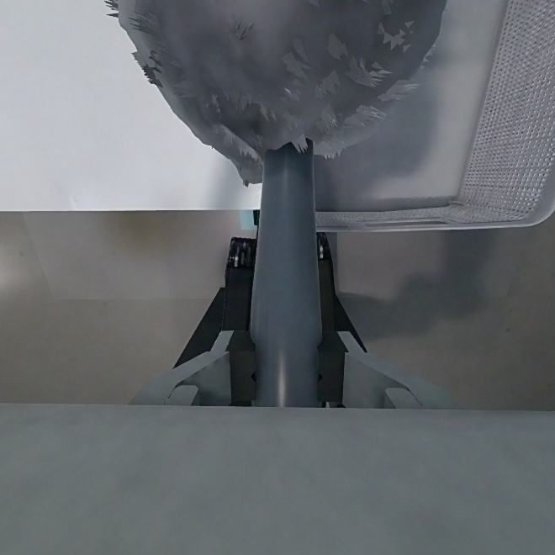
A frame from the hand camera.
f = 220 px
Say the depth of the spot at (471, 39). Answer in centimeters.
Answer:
27.5 cm
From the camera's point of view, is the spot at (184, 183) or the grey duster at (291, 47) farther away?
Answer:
the spot at (184, 183)
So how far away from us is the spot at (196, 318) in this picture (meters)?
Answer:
1.331 m
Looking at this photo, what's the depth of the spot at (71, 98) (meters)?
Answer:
0.299 m
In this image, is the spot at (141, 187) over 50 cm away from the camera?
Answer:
no
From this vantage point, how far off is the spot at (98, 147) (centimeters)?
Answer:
32.5 cm
